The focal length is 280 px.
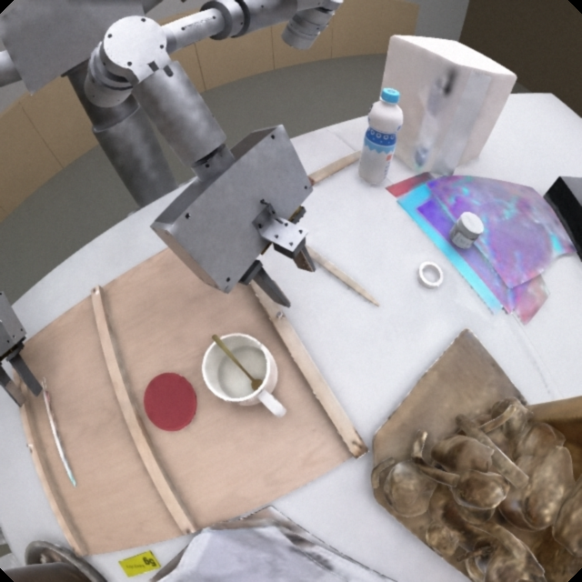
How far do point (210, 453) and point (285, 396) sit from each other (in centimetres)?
13.6

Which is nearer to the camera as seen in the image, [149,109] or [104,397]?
[149,109]

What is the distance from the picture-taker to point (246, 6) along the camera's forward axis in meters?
0.175

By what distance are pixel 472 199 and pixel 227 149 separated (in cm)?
54.8

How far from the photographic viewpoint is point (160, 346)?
0.394 m

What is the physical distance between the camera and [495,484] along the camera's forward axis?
16.2 cm

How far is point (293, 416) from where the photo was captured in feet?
1.147

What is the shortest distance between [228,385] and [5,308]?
0.385 metres

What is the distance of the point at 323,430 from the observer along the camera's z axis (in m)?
0.340

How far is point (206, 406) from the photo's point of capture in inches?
14.04

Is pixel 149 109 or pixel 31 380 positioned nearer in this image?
pixel 149 109

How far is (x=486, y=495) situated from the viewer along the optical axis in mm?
162

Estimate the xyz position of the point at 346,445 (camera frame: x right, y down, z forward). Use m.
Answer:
(0.073, 0.202, 0.320)

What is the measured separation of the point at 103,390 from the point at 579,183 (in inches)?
49.27

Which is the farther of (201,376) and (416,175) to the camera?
(416,175)

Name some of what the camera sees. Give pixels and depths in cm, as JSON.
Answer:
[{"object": "iridescent purple art sheets", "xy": [516, 245], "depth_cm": 45.0}, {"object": "wooden stick", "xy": [322, 259], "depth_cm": 44.4}, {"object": "white bottle", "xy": [381, 122], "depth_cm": 38.7}, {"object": "red round coaster", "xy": [165, 407], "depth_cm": 35.2}]

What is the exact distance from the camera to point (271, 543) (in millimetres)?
260

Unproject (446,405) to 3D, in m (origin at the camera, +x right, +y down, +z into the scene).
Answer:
(0.221, 0.162, 0.327)
